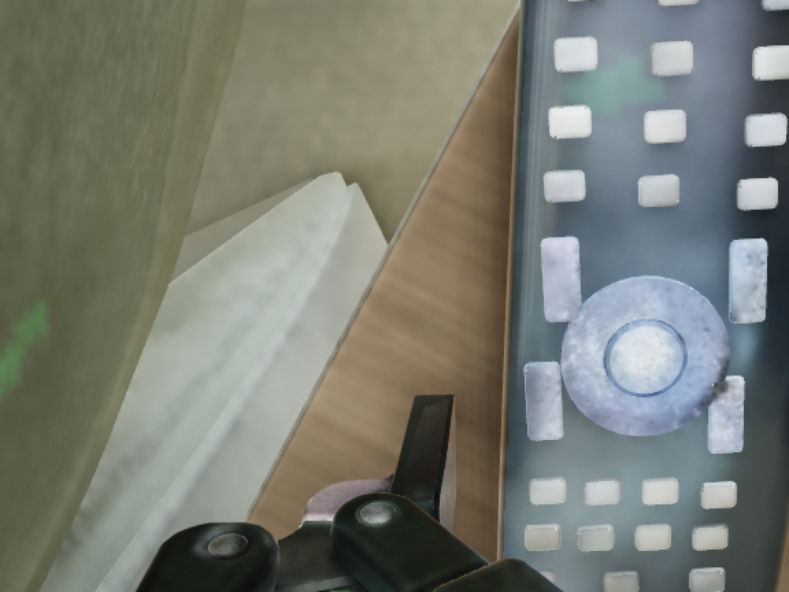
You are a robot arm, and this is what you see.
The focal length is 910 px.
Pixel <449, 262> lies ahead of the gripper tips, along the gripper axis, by 8 mm.
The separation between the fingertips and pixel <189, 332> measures 270 mm.
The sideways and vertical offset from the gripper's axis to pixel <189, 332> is 166 mm left and 60 mm down.
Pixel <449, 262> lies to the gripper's left.
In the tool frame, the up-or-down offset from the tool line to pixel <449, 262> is 29 mm up.
